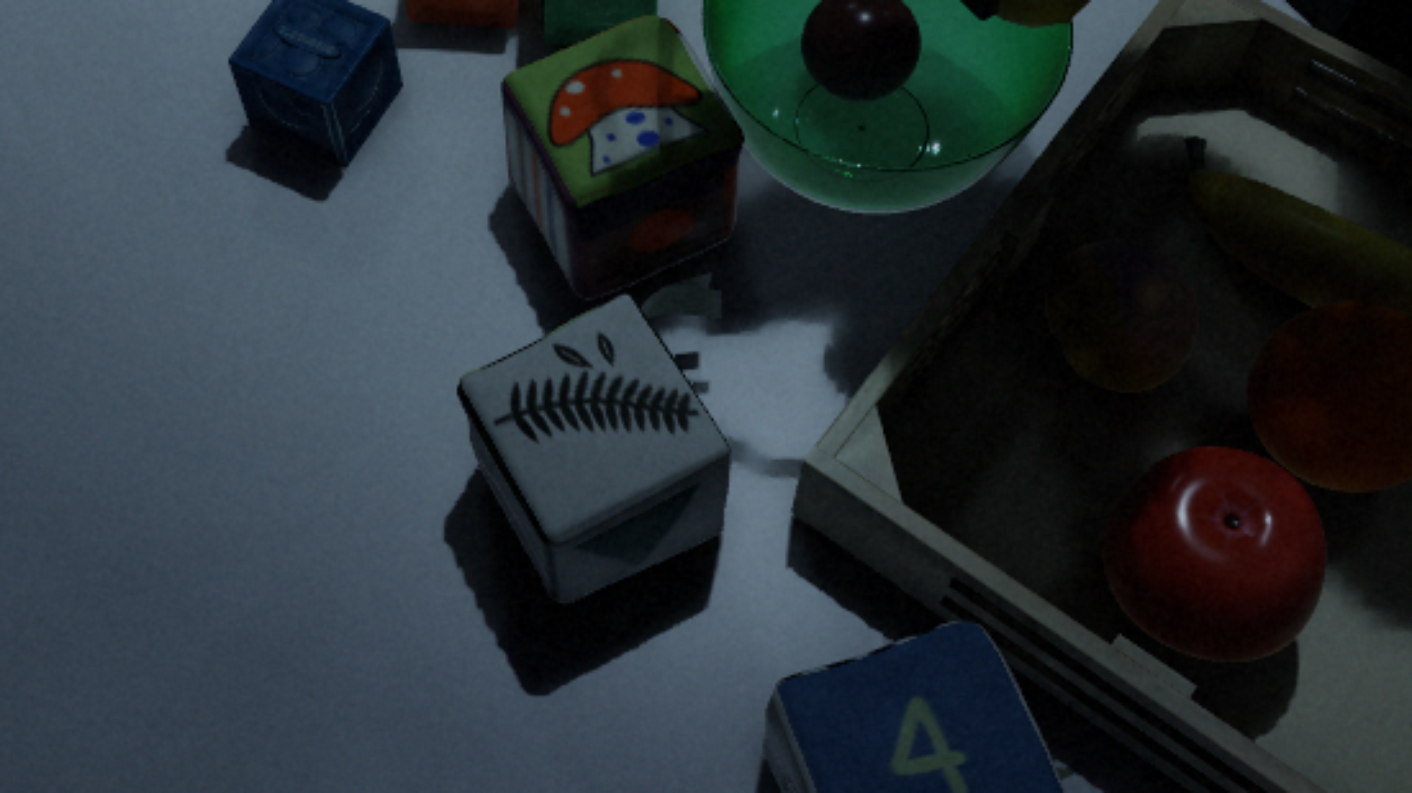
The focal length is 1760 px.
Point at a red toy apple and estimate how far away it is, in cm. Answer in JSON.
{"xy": [1256, 563], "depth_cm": 61.2}
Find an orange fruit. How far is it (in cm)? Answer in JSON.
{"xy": [1313, 396], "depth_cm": 65.8}
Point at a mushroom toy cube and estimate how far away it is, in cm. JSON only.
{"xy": [609, 147], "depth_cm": 71.2}
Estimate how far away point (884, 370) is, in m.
0.68
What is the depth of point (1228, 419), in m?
0.72
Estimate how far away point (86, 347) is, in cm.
77.4
